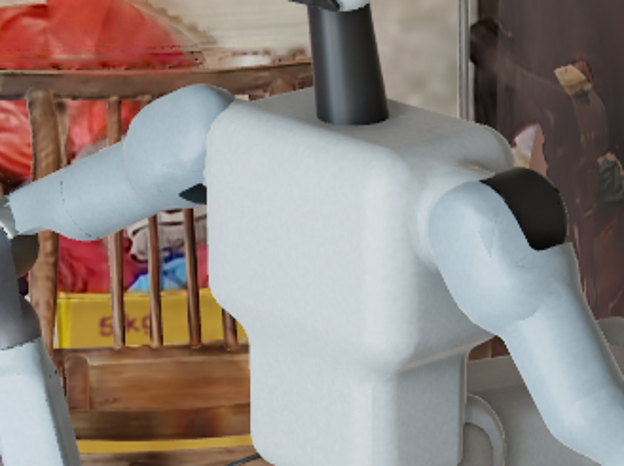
[INFO] dist the surface at (76, 233) to the surface at (613, 91): 0.90 m
[INFO] 3D dist the surface at (439, 444) to the surface at (0, 245): 0.59 m
[INFO] estimated 3D distance, the surface at (264, 230) to the surface at (484, 65): 1.53 m
[INFO] the surface at (439, 444) camera range: 3.48 m
[INFO] the surface at (76, 233) distance to camera: 3.70 m
[INFO] the surface at (613, 91) vs the surface at (264, 230) nearer: the surface at (264, 230)
[INFO] the surface at (484, 65) camera range: 4.92 m
